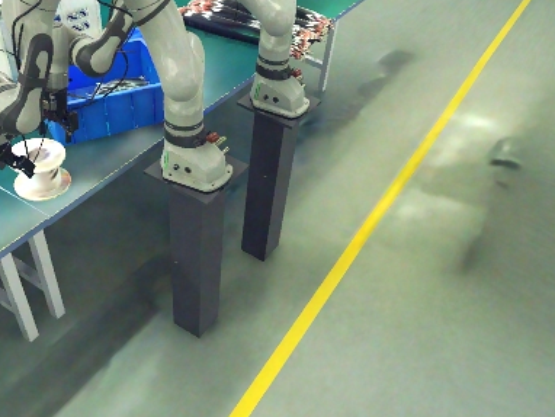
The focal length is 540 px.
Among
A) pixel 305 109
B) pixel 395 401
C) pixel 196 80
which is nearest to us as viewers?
pixel 196 80

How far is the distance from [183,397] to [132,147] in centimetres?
93.5

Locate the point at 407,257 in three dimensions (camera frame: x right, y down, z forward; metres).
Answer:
(0.644, 0.244, 2.645)

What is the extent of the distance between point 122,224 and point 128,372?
786 mm

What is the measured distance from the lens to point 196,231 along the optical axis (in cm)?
176.1

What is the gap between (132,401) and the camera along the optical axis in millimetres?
1974

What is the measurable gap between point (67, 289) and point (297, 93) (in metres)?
1.272

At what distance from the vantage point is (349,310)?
2377 mm

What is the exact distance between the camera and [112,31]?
1.536 metres

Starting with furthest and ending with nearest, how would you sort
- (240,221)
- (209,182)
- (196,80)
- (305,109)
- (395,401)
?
(240,221), (395,401), (305,109), (209,182), (196,80)

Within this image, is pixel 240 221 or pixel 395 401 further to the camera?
pixel 240 221

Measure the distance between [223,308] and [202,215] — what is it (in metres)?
0.728

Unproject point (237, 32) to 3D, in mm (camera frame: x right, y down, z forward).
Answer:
(-184, -814, 2496)

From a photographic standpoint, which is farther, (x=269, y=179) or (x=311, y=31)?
(x=311, y=31)

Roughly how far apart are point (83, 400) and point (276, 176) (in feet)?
3.583

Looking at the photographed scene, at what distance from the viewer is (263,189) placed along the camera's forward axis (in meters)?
2.231

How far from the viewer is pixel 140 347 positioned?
6.998ft

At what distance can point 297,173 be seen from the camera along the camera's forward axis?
301.4 centimetres

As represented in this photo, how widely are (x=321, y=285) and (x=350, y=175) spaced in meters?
0.839

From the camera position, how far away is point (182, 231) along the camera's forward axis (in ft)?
5.924

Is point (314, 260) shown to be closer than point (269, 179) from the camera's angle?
No

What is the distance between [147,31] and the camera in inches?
51.92

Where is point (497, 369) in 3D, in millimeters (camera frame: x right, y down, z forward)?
(928, 679, 2240)
